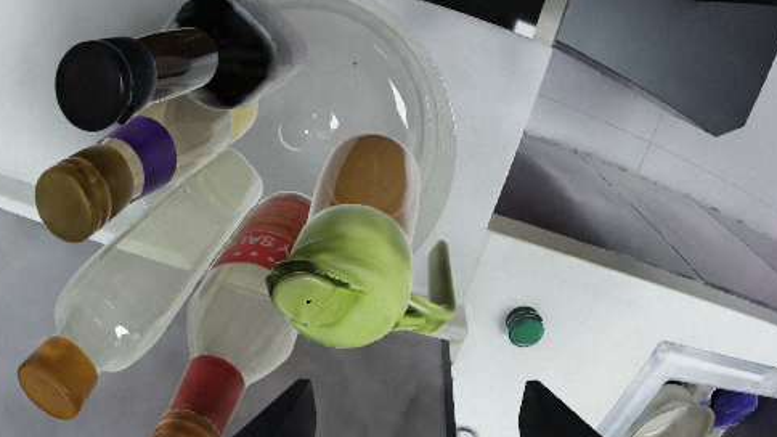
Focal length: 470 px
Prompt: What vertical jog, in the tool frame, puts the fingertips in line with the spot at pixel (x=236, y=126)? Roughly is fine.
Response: 2 centimeters up

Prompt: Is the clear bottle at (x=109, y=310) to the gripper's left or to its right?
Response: left

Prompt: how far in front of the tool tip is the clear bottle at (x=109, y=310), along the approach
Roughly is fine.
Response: 6 centimeters

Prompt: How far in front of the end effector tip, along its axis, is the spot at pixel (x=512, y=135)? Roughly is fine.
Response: 29 centimeters

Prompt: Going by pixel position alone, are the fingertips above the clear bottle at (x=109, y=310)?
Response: no

